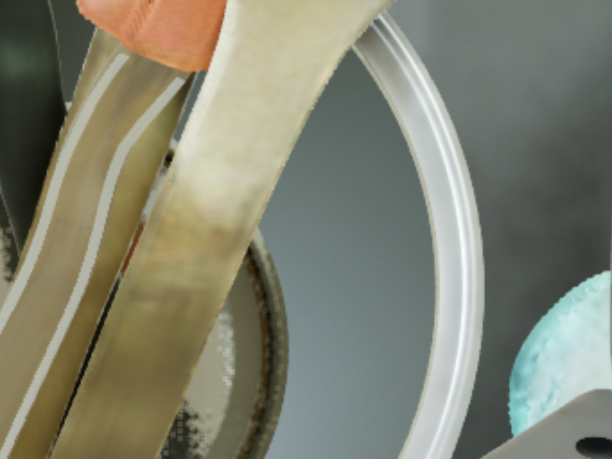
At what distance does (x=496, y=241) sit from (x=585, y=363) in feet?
0.516

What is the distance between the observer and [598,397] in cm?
10.8

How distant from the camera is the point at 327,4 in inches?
10.30

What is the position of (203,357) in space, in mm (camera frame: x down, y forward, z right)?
(34, 424, -27)

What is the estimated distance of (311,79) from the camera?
0.896 feet

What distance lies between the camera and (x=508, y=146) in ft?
1.469

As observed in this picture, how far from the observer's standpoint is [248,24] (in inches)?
10.46

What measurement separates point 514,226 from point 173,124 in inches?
6.60

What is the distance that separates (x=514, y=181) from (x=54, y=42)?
182 mm

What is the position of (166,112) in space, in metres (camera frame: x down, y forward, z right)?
(-0.022, 0.298, -0.026)

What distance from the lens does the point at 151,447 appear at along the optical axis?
35.6 cm

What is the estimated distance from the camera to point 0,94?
1.001 ft

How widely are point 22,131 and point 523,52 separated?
0.184 metres

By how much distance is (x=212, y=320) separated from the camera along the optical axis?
1.057ft

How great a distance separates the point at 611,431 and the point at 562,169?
1.153 ft

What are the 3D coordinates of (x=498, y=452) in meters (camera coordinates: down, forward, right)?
(0.014, 0.101, 0.012)

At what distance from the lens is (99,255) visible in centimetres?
32.6
